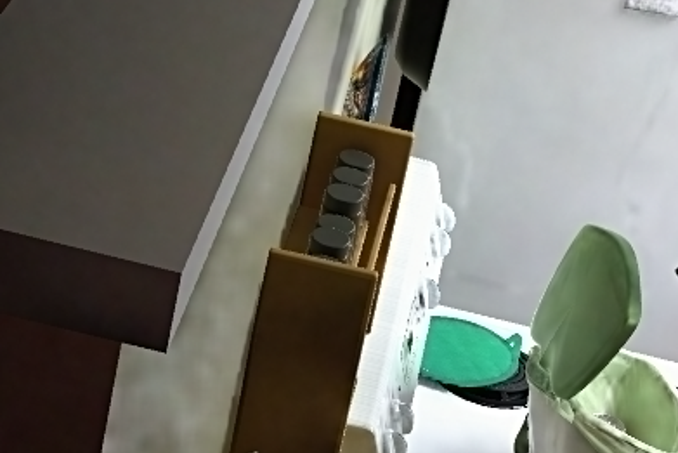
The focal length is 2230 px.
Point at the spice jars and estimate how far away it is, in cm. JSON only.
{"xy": [330, 236], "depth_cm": 217.8}
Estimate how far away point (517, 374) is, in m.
3.442
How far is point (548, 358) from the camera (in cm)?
295.6
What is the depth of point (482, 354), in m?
3.402
